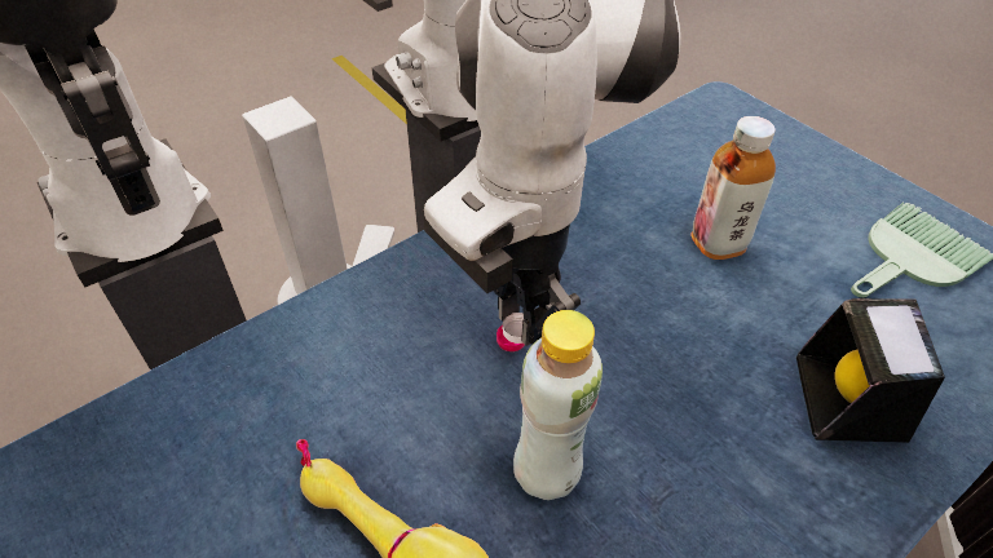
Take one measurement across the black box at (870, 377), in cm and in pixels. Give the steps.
True size ≈ 14.2 cm
Edges: (870, 298), (870, 441)
Apparent size = 441 - 298 = 143 px
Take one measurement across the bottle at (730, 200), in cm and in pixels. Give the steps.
True size ≈ 7.1 cm
Edges: (702, 191), (761, 210)
Apparent size = √((761 - 702)² + (210 - 191)²) = 62 px
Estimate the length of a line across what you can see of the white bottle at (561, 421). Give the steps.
True size ≈ 5.5 cm
Edges: (522, 416), (586, 425)
Apparent size = √((586 - 522)² + (425 - 416)²) = 65 px
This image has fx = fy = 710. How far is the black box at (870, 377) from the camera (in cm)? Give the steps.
Depth = focal length · true size / apparent size = 710 · 14.2 / 143 = 70.5 cm
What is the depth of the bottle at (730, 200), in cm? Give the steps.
Depth = focal length · true size / apparent size = 710 · 7.1 / 62 = 81.3 cm
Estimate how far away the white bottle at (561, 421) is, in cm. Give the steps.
Depth = focal length · true size / apparent size = 710 · 5.5 / 65 = 60.1 cm
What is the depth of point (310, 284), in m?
1.216
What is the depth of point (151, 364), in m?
0.962
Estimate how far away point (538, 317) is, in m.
0.674
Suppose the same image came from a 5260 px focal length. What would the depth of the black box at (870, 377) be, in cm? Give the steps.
Depth = focal length · true size / apparent size = 5260 · 14.2 / 143 = 522.3 cm
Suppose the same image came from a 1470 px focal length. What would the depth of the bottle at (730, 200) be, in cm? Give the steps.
Depth = focal length · true size / apparent size = 1470 · 7.1 / 62 = 168.3 cm
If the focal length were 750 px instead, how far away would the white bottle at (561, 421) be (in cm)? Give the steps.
Depth = focal length · true size / apparent size = 750 · 5.5 / 65 = 63.5 cm
